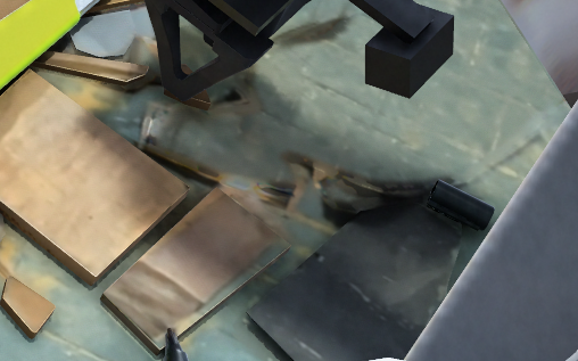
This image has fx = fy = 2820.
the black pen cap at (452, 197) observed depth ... 1.42 m.
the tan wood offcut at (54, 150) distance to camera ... 1.35 m.
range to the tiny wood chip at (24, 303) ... 1.29 m.
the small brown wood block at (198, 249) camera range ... 1.35 m.
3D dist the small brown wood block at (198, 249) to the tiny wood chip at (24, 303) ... 0.10 m.
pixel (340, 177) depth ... 1.42 m.
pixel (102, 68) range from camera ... 1.40 m.
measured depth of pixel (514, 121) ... 1.49 m.
